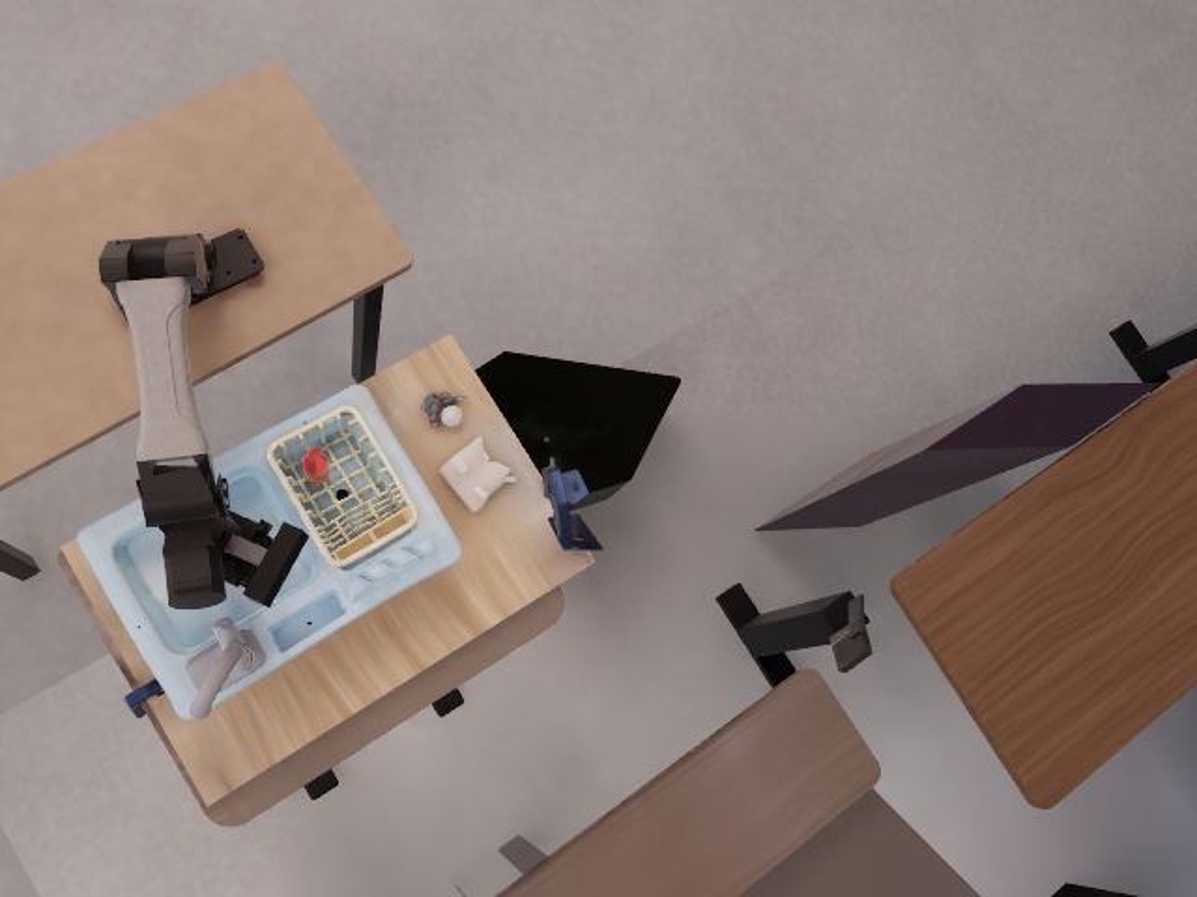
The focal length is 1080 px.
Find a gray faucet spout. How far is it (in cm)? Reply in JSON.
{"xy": [216, 681], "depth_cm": 115.6}
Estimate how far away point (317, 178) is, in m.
1.610
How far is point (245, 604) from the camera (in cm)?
138.8
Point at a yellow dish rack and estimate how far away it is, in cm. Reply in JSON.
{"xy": [374, 537], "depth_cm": 138.3}
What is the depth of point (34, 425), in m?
1.437
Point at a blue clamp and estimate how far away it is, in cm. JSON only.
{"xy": [571, 533], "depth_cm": 152.7}
